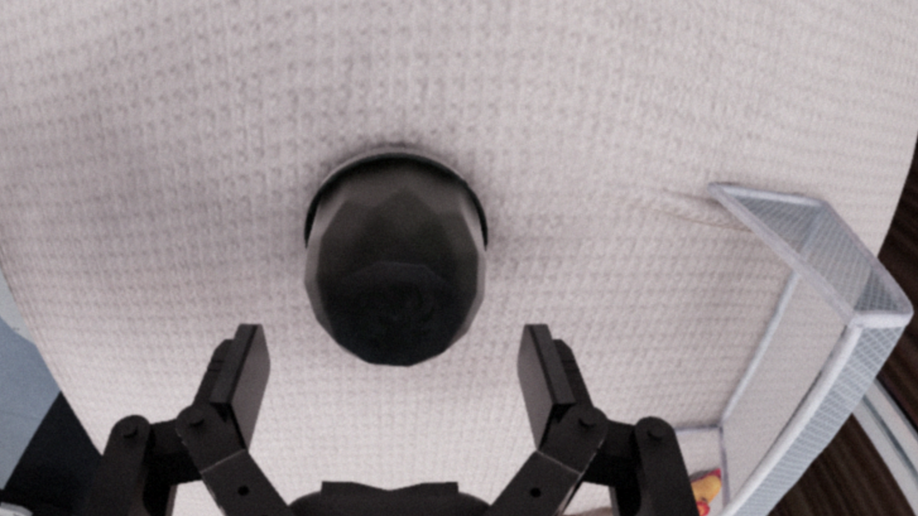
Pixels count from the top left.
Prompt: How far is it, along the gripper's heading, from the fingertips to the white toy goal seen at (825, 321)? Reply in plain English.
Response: 2.4 centimetres in the pointing direction.

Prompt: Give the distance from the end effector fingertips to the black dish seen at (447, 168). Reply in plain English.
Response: I'd put it at 7.5 centimetres.

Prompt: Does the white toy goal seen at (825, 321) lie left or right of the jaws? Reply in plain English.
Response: The answer is right.

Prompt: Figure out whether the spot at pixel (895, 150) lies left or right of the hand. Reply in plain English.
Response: Right, no doubt.

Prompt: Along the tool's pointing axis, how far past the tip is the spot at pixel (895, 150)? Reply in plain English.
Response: 8.0 centimetres from the fingertips.

